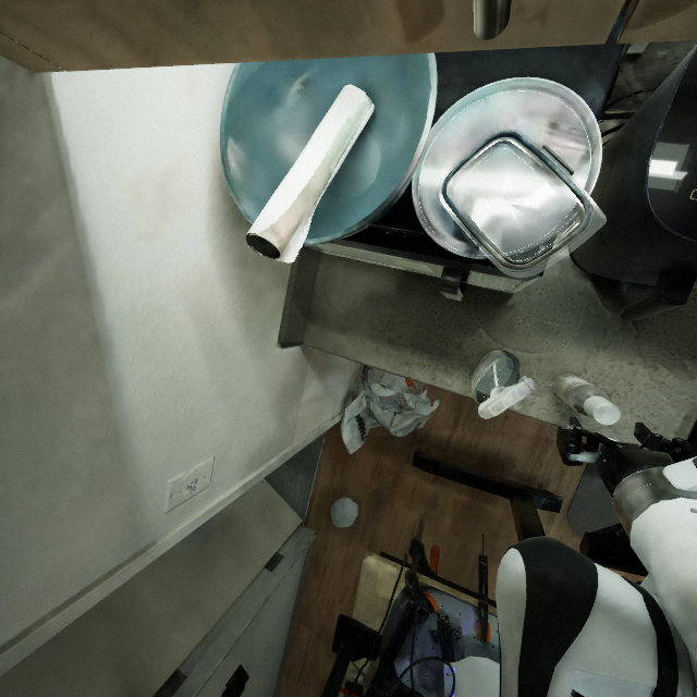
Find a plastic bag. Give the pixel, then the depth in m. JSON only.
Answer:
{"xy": [410, 404], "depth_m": 1.305}

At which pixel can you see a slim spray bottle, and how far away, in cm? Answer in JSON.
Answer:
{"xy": [577, 396], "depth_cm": 52.1}

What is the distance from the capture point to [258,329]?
710 mm

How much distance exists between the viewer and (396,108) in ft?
1.434

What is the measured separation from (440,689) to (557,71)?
123.9cm

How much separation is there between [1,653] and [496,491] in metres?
1.511

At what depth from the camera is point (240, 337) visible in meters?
0.659

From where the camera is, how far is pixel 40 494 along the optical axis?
15.61 inches

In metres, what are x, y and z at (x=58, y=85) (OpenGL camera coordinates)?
(-0.290, 0.263, -0.311)

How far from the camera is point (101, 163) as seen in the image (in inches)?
14.18

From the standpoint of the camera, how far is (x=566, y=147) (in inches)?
15.25

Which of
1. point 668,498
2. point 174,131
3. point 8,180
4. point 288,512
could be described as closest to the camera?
point 668,498

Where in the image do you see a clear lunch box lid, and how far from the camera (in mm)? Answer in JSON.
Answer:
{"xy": [527, 220], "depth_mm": 401}

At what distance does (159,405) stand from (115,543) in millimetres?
241

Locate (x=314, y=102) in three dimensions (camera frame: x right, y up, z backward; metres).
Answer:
(-0.053, 0.377, -0.478)

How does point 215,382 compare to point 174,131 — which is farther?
point 215,382

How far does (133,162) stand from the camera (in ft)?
1.277

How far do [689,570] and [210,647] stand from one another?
1680 mm

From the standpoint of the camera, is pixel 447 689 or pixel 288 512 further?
pixel 288 512

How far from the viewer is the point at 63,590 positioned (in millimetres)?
459
